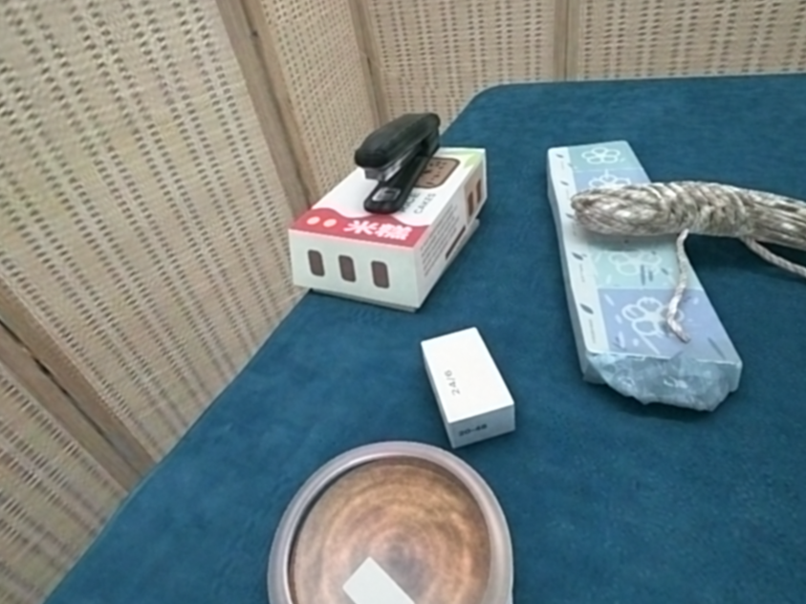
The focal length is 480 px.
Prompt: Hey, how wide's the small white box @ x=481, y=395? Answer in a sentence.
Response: To grasp the small white box @ x=481, y=395, the gripper must open about 0.039 m.

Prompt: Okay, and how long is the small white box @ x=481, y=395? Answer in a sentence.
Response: The length of the small white box @ x=481, y=395 is about 0.067 m.

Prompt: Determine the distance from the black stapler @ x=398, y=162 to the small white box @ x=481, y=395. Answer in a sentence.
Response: The black stapler @ x=398, y=162 and the small white box @ x=481, y=395 sit about 0.201 m from each other.

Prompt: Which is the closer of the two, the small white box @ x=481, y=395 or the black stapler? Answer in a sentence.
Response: Of the small white box @ x=481, y=395 and the black stapler, the shallower in depth is the small white box.

